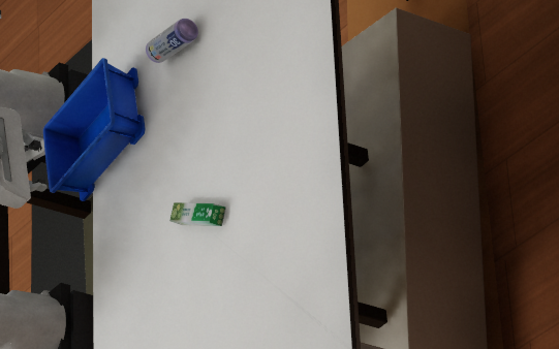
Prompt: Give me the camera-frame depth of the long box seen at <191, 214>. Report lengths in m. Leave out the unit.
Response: 4.42

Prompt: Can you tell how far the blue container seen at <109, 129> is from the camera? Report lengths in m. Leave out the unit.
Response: 4.68

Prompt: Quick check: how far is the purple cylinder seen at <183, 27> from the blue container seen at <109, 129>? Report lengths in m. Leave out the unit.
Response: 0.24

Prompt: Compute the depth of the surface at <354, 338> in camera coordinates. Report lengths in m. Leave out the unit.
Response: 3.96

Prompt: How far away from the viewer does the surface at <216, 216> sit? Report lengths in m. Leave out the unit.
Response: 4.37

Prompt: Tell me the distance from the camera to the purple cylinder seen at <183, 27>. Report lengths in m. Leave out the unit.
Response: 4.62

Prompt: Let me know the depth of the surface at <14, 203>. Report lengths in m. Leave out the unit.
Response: 4.55

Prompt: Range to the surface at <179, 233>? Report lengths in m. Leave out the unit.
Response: 4.50

